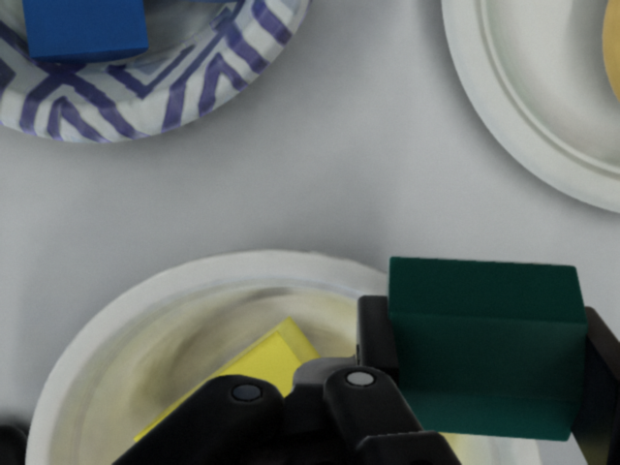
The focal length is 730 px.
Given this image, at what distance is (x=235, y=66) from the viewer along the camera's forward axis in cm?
21.5

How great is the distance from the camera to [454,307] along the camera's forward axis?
0.492 feet

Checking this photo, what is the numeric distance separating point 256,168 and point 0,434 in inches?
5.38

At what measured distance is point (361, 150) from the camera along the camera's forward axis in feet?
0.835

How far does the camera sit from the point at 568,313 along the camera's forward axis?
148 millimetres

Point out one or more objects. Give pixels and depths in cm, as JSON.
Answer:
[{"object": "green block", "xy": [518, 379], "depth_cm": 14.7}]

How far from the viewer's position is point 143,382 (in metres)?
0.259

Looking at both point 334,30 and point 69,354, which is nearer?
point 69,354

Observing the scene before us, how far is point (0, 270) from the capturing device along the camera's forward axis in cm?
27.2

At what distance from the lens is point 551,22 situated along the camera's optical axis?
24.0 centimetres

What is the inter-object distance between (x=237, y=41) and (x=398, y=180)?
7.7 centimetres

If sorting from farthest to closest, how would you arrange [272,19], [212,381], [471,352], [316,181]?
1. [316,181]
2. [272,19]
3. [471,352]
4. [212,381]

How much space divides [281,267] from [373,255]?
6.8 cm

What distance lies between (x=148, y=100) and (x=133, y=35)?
27mm

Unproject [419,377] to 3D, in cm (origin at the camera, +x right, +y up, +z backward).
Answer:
(2.2, -2.9, -14.9)

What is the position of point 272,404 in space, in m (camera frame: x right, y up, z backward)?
(-0.006, -0.027, -0.113)

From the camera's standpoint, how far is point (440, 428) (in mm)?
158

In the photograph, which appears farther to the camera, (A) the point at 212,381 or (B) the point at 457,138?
(B) the point at 457,138
